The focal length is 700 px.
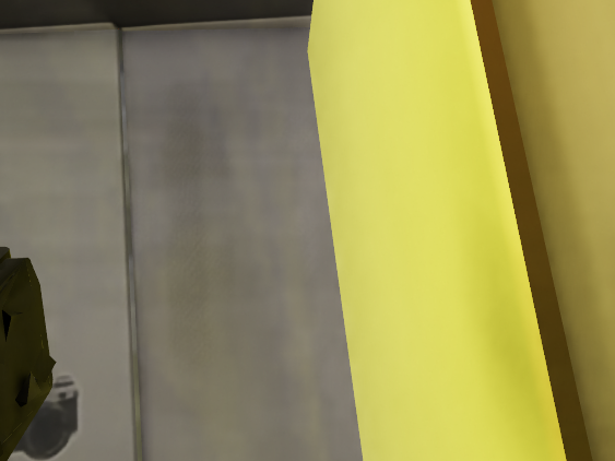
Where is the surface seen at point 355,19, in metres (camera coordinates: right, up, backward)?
(0.011, 0.048, -0.155)

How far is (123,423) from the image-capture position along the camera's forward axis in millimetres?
323

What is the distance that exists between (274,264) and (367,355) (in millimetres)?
160

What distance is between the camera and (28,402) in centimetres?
6.8

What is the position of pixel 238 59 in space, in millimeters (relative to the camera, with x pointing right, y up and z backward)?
(-37, 93, -375)

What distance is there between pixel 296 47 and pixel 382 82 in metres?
0.26

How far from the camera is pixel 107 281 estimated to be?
336 millimetres

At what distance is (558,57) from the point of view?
0.269 ft

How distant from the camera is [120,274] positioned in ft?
1.11

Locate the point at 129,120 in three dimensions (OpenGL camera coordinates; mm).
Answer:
(-91, 57, -358)

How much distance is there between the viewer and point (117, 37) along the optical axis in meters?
0.36

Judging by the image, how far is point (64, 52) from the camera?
0.36 meters

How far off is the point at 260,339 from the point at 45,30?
19.3cm

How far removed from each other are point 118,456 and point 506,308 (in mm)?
277

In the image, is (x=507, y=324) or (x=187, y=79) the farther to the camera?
(x=187, y=79)

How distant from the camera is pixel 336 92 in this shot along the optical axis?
7.80 inches

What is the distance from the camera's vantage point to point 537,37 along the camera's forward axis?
0.08m

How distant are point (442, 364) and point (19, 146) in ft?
0.95

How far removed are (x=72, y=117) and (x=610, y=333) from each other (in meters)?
0.32
